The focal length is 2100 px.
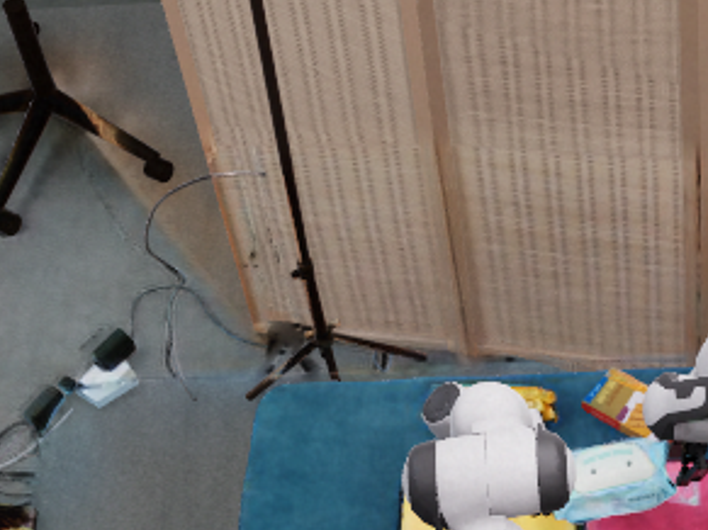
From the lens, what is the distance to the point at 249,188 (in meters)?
4.233

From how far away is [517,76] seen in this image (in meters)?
3.734

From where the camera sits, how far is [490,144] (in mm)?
3921

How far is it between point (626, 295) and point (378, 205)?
525mm

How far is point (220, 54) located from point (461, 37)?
48.2 cm

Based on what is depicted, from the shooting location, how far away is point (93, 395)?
4538 millimetres

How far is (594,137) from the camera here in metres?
3.762

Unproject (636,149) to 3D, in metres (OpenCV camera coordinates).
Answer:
(0.505, -0.208, 3.737)

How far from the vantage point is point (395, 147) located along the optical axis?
403.4 cm

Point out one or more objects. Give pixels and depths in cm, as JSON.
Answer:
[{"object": "white power strip", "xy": [93, 387], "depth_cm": 455.0}]

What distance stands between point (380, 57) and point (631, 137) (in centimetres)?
48.6

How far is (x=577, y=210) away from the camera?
395.0 cm

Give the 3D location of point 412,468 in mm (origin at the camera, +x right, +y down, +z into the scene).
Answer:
(73, 256, 2637)

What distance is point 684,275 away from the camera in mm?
3960
